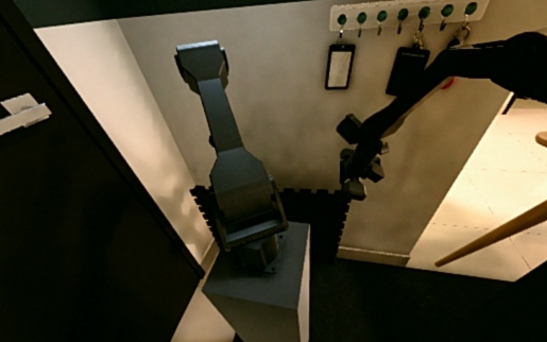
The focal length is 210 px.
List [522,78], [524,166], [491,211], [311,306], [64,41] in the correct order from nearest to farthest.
1. [522,78]
2. [64,41]
3. [311,306]
4. [491,211]
5. [524,166]

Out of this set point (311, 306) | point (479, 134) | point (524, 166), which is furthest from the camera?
point (524, 166)

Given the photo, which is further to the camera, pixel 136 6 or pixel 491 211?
pixel 491 211

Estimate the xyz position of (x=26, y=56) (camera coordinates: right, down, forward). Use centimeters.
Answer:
(-50.9, -23.3, 48.3)

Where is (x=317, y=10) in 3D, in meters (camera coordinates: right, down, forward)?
(0.107, -0.378, 0.519)

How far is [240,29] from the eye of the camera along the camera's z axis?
0.59 m

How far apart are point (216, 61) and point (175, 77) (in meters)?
0.44

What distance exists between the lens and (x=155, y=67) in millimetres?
714

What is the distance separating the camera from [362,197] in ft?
1.81

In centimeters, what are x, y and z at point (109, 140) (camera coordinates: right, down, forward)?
(-46.7, -8.3, 64.1)

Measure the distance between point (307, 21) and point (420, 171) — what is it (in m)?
0.59

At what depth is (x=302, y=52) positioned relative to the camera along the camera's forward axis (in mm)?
580

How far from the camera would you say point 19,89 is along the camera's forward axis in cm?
47.4

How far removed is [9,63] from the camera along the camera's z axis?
46.0cm

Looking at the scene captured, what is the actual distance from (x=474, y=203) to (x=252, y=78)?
1.62 meters

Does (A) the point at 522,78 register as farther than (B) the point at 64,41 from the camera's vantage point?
No

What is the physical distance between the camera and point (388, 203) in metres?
0.82

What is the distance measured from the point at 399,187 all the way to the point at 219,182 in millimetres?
743

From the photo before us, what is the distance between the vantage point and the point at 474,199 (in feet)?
4.37

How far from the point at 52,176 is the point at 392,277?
133.8 centimetres

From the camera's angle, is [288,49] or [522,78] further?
[288,49]

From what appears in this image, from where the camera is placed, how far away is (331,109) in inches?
25.64

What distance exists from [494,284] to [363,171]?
1041 mm
